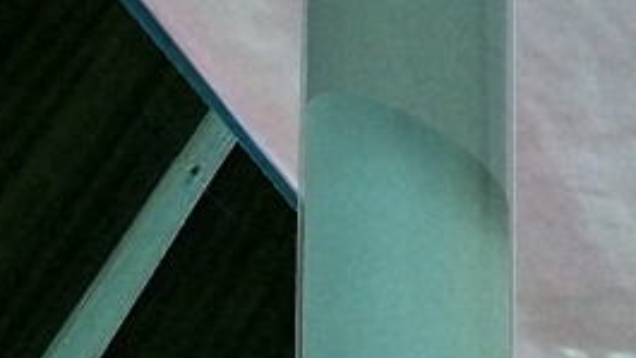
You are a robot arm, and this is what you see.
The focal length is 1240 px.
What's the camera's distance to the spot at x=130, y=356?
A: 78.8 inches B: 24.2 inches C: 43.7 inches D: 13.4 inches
C: 43.7 inches

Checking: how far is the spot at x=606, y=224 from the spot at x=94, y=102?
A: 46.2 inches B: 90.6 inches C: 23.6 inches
C: 23.6 inches

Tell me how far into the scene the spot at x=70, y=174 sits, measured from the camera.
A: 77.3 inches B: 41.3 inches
B: 41.3 inches

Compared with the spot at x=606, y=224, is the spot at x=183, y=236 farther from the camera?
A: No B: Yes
B: Yes

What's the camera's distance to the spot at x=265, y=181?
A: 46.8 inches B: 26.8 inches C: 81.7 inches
A: 46.8 inches

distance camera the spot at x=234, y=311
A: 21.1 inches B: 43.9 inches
B: 43.9 inches

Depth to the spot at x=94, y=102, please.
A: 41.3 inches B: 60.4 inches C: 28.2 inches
A: 41.3 inches

